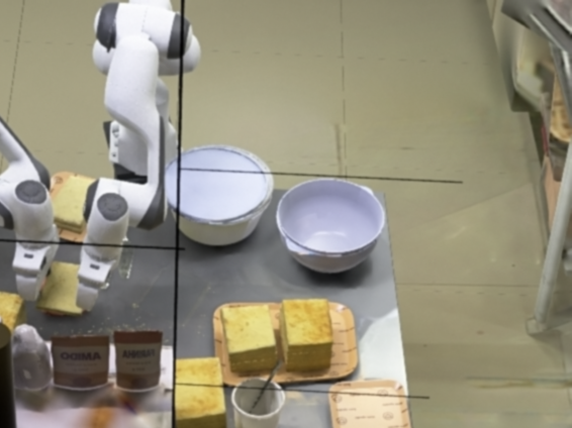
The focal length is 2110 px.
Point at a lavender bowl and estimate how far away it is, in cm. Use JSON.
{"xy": [347, 234], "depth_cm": 513.4}
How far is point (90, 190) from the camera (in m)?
4.676
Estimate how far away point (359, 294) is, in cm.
501.2
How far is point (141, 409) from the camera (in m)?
4.410
